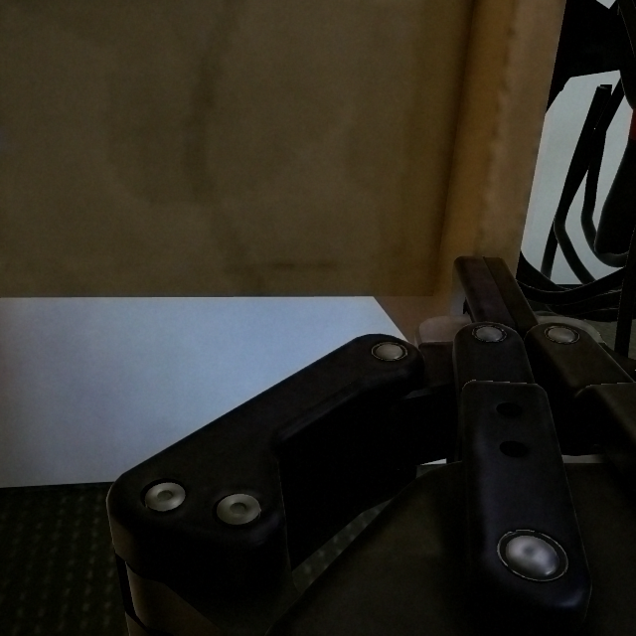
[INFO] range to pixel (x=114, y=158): 0.174 m.
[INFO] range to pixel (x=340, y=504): 0.120 m.
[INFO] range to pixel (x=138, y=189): 0.178 m.
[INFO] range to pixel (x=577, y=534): 0.077 m.
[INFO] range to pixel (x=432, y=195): 0.194 m.
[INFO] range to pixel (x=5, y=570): 0.907 m.
